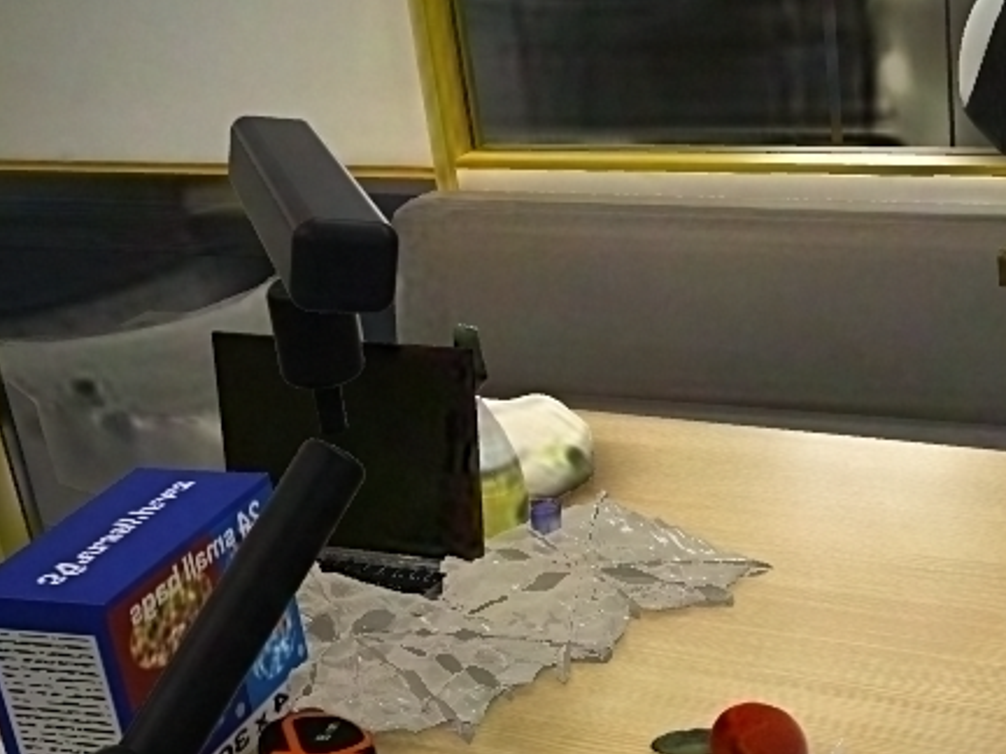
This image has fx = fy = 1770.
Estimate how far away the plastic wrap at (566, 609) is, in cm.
158.5
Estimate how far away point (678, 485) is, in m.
1.850
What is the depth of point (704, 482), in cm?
185.1
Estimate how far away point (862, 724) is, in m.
1.399
